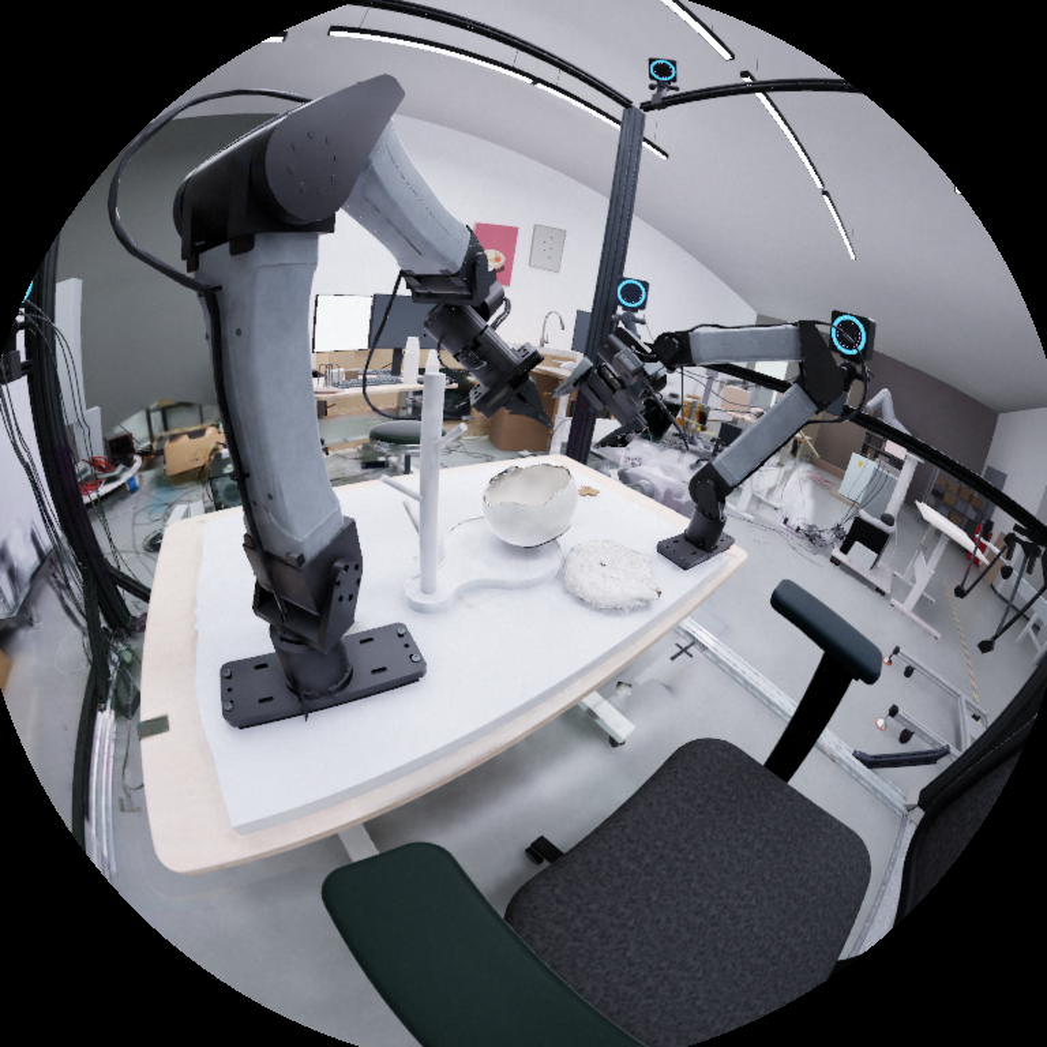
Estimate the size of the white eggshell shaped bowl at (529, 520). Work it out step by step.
Actual span ≈ 12.7 cm
Edges: (481, 505), (577, 505)
Apparent span = 577 - 481 = 96 px
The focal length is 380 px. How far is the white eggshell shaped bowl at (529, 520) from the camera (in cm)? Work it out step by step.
Distance = focal length × actual span / apparent span = 380 × 12.7 / 96 = 50.3 cm
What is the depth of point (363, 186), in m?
0.16
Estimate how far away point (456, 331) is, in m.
0.37
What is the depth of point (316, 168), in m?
0.10
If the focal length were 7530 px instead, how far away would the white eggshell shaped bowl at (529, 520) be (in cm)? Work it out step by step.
Distance = focal length × actual span / apparent span = 7530 × 12.7 / 96 = 996.2 cm
